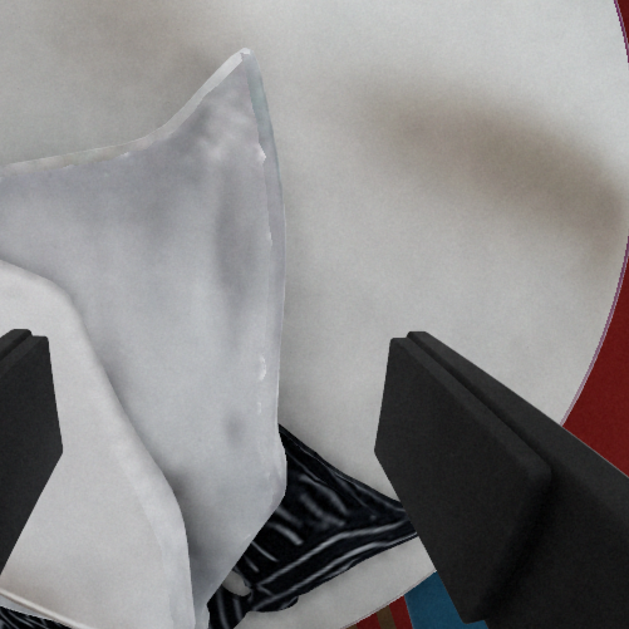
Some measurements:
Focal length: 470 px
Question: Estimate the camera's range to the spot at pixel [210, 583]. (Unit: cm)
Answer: about 19.1 centimetres

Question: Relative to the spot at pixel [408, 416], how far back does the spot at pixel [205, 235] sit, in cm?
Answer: about 5.1 centimetres

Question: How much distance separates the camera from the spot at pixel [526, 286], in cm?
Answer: about 20.7 centimetres

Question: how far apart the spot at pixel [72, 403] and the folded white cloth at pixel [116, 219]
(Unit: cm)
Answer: about 5.9 centimetres

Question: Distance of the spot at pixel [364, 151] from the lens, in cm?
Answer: about 18.5 centimetres

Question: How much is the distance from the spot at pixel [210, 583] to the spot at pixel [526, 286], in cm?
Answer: about 20.1 centimetres

